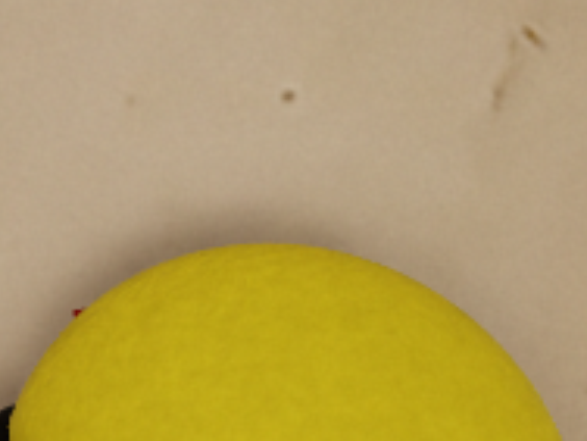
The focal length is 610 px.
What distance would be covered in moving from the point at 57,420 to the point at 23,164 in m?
0.05

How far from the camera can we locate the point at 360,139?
108 mm

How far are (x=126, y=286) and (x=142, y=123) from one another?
3.4 centimetres

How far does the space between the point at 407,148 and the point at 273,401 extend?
5.6 cm

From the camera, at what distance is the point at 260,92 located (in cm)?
10.6

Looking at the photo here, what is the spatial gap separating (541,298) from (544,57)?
0.04 meters

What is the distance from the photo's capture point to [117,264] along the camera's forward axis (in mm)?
101

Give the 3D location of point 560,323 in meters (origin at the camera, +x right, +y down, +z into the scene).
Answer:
(0.040, 0.017, 0.113)

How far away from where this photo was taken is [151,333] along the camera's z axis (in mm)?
72

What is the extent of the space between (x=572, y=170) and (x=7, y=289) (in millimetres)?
93

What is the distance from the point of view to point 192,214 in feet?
0.34

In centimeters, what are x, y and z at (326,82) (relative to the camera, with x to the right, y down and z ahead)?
(0.4, -2.2, 10.8)

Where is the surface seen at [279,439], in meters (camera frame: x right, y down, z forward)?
(-0.002, 0.023, 0.066)

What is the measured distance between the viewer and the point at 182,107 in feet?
0.34

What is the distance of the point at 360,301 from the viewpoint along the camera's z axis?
3.05 inches

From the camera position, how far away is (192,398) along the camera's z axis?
67mm

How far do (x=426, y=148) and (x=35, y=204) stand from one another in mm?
65

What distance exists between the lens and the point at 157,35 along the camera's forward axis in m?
0.10
